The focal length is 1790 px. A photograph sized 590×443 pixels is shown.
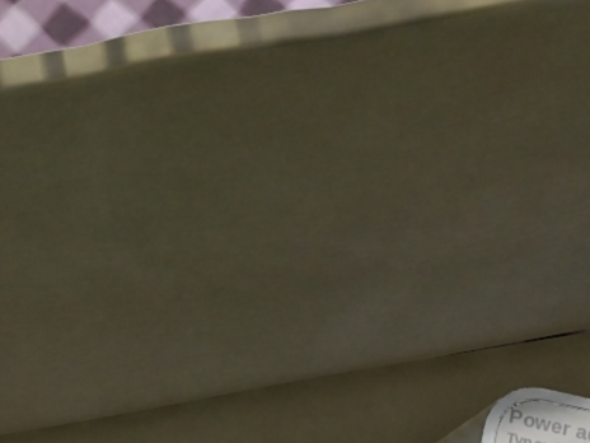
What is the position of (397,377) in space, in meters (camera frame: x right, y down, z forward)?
(0.012, 0.018, 0.213)

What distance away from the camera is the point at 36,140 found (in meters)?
0.116

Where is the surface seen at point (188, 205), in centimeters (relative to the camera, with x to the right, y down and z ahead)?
(-0.8, -0.1, 13.7)

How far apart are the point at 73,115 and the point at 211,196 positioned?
0.080 feet

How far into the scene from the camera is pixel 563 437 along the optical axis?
16.8cm

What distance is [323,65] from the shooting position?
11.5cm

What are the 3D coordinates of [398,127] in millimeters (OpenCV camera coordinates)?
(7, -7, 130)

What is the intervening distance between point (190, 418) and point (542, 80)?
9.4cm

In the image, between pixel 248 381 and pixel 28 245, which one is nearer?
pixel 28 245

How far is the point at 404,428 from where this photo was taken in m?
0.212

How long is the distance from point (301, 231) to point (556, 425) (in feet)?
0.115

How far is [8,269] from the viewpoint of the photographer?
143 millimetres

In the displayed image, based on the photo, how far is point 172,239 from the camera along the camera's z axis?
0.144 meters

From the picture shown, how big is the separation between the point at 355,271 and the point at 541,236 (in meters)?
0.017

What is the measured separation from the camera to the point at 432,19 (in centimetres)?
11.1

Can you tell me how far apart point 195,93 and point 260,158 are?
0.053ft

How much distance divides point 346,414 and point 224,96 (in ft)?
0.331

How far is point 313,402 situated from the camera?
8.32 inches

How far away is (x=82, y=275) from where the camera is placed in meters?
0.149
